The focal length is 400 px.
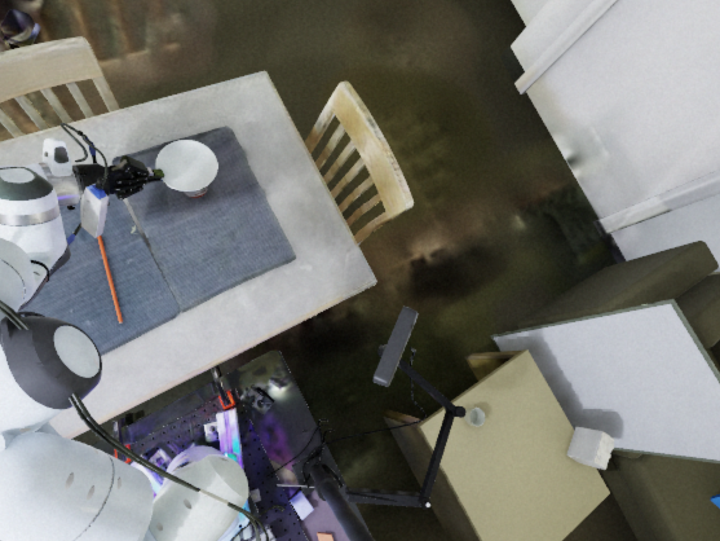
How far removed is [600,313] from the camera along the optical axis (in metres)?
1.53

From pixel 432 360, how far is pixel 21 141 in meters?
1.73

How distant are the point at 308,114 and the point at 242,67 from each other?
404mm

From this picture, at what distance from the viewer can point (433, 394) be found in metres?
0.95

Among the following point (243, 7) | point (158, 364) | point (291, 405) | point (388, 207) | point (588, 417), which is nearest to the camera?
point (158, 364)

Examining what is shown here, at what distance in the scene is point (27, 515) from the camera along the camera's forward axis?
40.4 cm

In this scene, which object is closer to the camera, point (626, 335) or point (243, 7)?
point (626, 335)

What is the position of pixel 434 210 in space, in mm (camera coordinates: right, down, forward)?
(403, -322, 2171)

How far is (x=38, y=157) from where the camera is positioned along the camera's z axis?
1019mm

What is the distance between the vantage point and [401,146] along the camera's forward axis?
2205 millimetres

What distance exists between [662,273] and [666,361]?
1.378 feet

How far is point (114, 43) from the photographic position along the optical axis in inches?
75.12

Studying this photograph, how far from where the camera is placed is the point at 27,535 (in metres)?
0.41

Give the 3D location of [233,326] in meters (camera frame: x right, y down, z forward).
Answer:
(-0.330, 0.147, 1.054)

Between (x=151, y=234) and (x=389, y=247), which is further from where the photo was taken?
(x=389, y=247)

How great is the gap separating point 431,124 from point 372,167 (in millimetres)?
1271

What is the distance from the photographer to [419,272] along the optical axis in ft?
6.78
